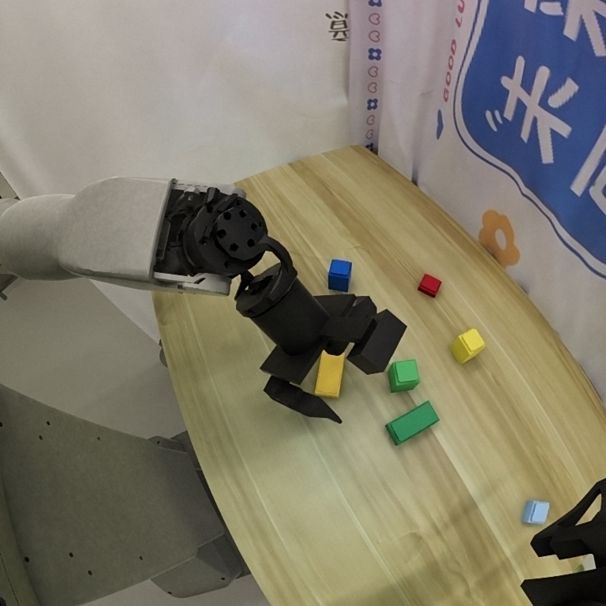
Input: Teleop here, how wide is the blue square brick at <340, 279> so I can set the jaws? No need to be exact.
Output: Close to 3 cm.
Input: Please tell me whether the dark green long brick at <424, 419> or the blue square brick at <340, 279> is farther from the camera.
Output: That's the blue square brick.
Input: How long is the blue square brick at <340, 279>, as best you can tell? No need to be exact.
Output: Around 5 cm long.
